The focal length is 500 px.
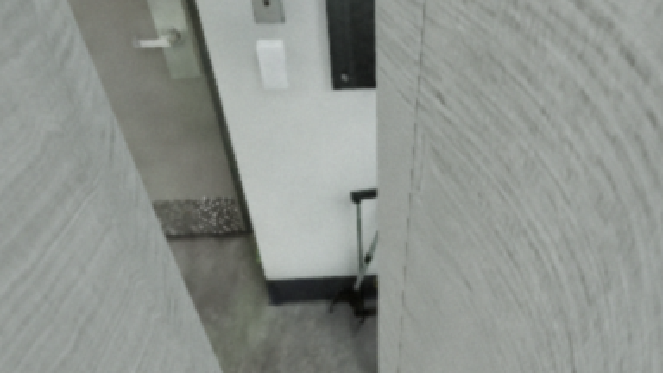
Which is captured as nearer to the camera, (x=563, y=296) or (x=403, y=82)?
(x=563, y=296)

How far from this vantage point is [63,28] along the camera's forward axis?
0.071 m

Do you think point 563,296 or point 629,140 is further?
point 563,296

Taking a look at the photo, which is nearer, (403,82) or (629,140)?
(629,140)

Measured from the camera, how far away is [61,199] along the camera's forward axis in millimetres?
68

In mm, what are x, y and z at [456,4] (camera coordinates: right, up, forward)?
(26, 38, 101)

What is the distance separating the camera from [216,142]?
76.97 inches

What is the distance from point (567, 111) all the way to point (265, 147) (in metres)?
1.423

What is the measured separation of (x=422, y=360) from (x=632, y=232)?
0.485 feet

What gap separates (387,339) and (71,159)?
0.202 meters

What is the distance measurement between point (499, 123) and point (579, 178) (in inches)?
1.04

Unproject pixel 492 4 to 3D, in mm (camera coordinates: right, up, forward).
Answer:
(30, 34, 90)

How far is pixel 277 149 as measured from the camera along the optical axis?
1478 millimetres

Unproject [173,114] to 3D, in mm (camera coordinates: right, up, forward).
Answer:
(-564, 260, 1878)

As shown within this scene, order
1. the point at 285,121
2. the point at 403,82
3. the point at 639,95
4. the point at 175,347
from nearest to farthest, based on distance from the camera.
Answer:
the point at 639,95 < the point at 175,347 < the point at 403,82 < the point at 285,121

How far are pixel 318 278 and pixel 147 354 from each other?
1827 millimetres

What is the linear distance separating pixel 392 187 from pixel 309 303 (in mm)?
1870

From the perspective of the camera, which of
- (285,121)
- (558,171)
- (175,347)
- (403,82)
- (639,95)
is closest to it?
(639,95)

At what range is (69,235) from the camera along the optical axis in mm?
70

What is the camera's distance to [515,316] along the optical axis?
0.349 feet

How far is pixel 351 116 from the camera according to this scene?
54.89 inches

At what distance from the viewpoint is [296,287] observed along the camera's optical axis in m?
1.926

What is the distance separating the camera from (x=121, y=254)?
82 mm
